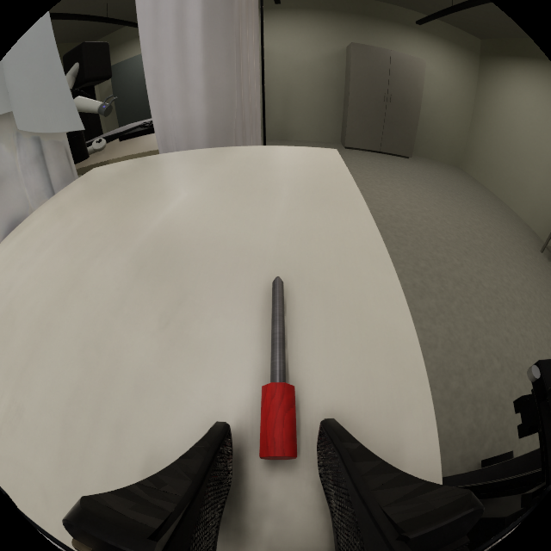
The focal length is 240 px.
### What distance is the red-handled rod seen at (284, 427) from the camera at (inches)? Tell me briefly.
3.5 inches from the camera.

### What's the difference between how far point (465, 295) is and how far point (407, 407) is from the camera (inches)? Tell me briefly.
40.2 inches behind.

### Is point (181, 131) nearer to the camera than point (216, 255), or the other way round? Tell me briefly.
Should be point (216, 255).

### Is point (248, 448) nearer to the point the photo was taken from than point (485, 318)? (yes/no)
yes

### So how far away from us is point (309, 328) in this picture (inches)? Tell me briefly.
Roughly 5.8 inches from the viewpoint.

